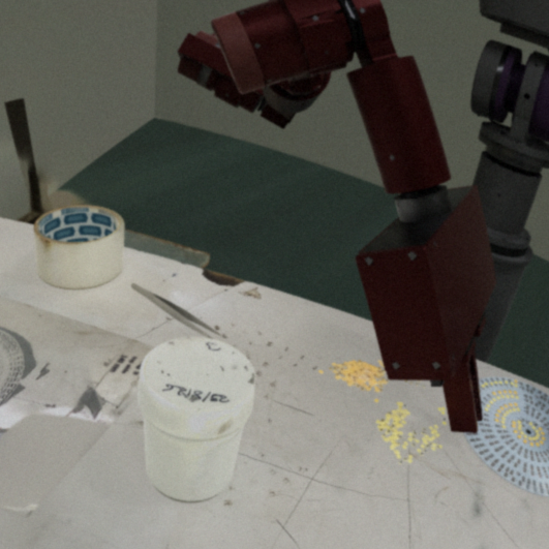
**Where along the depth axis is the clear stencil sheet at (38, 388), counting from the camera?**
382 mm

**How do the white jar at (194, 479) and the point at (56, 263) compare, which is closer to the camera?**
the white jar at (194, 479)

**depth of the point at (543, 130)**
705 mm

